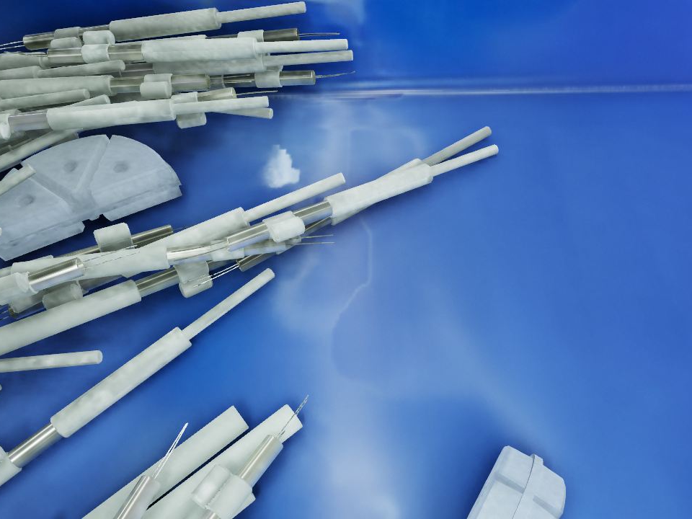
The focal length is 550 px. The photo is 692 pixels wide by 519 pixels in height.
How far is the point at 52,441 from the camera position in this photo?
100mm

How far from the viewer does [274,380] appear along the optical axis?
0.348 feet

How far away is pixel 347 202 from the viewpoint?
0.115 m

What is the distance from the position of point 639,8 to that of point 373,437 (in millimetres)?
122

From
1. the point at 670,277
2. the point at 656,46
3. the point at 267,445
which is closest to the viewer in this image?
the point at 267,445

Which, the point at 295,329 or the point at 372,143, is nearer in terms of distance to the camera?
the point at 295,329

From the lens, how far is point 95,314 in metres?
0.107

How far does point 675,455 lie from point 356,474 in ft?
0.184

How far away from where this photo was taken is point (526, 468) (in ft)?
0.264

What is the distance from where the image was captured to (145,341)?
11.3 centimetres

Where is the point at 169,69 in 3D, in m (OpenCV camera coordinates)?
(-0.042, -0.045, 0.134)

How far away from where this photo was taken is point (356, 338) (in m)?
0.110

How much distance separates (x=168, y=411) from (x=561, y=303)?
0.080 metres

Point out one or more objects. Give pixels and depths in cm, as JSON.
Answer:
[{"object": "white rod", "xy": [405, 183], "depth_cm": 12.1}]

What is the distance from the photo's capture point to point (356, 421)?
0.101 m

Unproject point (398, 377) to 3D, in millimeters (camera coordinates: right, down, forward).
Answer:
(10, 23, 105)

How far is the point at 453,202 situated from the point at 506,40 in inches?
1.89

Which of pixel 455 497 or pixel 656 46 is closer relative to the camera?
pixel 455 497
